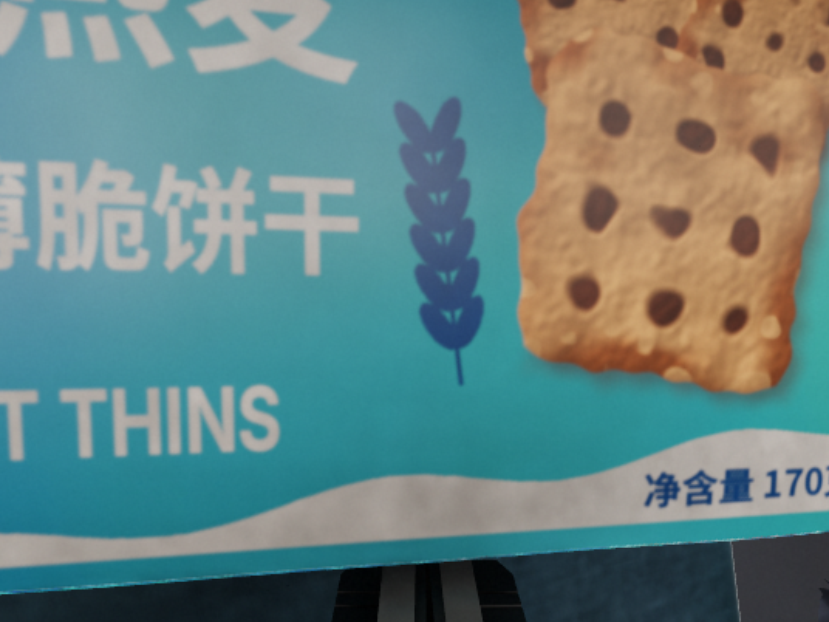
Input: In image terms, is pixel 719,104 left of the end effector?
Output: nope
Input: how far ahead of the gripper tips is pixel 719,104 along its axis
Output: 0.4 inches or so.
